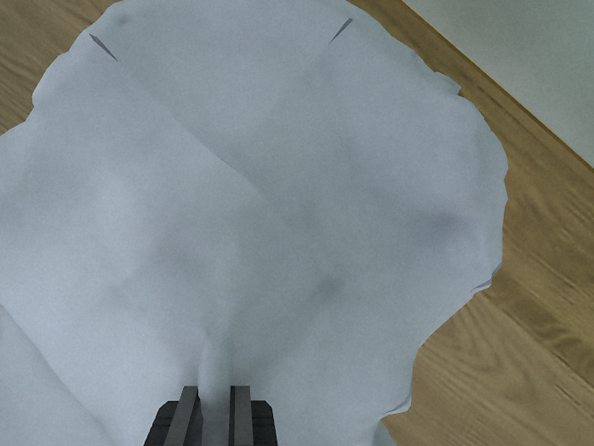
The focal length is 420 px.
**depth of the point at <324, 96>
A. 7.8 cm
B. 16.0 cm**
B.

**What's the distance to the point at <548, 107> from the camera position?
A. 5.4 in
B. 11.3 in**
B.

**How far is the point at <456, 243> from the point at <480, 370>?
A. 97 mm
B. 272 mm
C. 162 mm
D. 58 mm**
C.

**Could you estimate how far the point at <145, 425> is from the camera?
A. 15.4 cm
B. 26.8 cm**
A.

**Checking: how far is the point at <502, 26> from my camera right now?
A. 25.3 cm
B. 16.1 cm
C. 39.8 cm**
A.

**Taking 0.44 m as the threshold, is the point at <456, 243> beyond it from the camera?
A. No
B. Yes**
A.

